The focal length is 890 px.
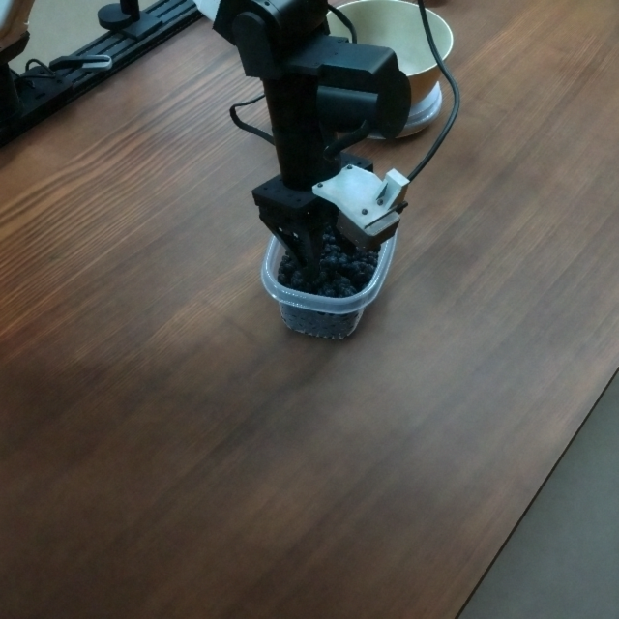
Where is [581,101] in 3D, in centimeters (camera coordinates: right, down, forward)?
(35.3, -27.0, 115.9)

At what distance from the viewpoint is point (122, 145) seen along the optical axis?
1101 millimetres

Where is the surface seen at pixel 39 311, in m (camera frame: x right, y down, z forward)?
(-0.280, 0.002, 0.926)

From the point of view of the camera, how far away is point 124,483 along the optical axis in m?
0.796

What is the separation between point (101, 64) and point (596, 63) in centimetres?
66.3

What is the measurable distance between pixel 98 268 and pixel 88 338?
98mm

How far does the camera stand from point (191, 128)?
1.123m

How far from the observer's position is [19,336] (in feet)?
2.971

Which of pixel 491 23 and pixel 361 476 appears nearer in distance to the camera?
pixel 361 476

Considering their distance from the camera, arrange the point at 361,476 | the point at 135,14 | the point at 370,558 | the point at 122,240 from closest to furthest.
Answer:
the point at 370,558 < the point at 361,476 < the point at 122,240 < the point at 135,14

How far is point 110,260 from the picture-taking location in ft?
3.195

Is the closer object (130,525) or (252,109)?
(130,525)

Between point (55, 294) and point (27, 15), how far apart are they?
0.301 m

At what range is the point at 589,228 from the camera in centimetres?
100.6

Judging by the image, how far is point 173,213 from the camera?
1.023 metres

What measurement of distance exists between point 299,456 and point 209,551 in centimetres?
12.0

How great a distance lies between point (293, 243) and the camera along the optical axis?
857 mm
